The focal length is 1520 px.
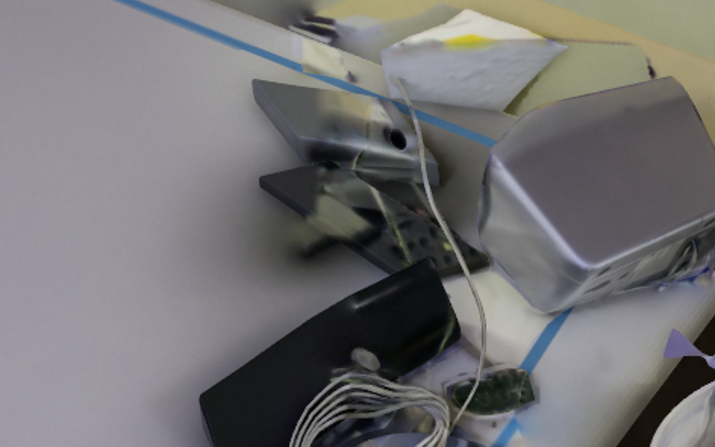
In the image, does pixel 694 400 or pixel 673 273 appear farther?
pixel 673 273

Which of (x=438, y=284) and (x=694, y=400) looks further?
(x=438, y=284)

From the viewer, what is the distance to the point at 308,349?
36.74 inches

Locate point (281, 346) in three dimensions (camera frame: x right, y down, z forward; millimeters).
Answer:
(-47, 75, 926)

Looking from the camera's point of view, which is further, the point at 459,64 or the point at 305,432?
the point at 459,64

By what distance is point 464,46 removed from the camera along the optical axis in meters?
1.109

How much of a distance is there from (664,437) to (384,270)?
0.871ft

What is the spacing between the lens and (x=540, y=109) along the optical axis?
3.194ft

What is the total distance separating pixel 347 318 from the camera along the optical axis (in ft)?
3.102

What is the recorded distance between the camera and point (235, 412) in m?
0.901

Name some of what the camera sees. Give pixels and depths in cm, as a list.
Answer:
- green circuit board (503, 394): 92.6 cm
- silver box (617, 170): 95.1 cm
- grey angular casing (332, 126): 109.4 cm
- black elongated box (262, 429): 90.6 cm

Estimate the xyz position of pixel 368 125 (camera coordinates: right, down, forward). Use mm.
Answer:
(8, -71, 1095)

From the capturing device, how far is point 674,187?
3.104 feet

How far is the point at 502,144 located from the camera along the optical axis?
3.120ft

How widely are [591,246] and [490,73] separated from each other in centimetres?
23.1

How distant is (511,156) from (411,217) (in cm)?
11.3

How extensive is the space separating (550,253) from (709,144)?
12.6cm

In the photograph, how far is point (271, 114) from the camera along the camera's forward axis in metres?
1.120
